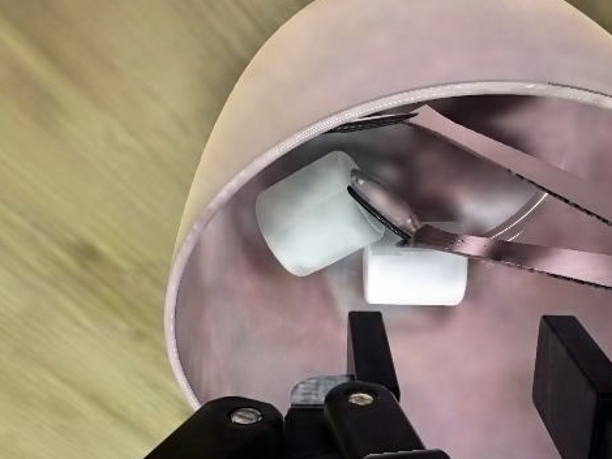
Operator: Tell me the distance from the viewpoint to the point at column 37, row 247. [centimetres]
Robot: Close to 26.6 cm.
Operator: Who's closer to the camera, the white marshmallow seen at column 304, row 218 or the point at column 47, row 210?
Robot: That would be the white marshmallow seen at column 304, row 218.
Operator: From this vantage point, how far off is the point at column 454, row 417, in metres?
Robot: I'd say 0.224 m.
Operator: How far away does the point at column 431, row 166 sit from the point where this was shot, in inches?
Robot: The point at column 431, row 166 sits about 9.2 in away.
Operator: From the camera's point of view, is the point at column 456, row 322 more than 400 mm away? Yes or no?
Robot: no
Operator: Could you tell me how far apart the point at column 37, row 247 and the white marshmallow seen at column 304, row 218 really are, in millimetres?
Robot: That's roughly 107 mm.
